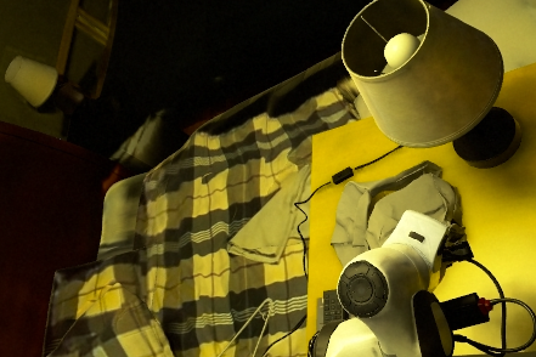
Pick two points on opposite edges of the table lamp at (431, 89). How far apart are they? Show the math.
Physical size ≈ 21.4 cm
Opposite edges: (401, 145), (467, 24)
Size in the image = sqrt((467 - 401)^2 + (145 - 24)^2) = 138 px
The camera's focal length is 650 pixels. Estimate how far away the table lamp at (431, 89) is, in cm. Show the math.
Depth = focal length * physical size / size in the image = 650 * 21.4 / 138 = 100.8 cm
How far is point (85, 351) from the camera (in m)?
2.166
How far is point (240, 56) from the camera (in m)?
2.950
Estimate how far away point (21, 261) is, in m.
2.576
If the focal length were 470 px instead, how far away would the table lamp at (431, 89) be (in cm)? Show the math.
Depth = focal length * physical size / size in the image = 470 * 21.4 / 138 = 72.9 cm
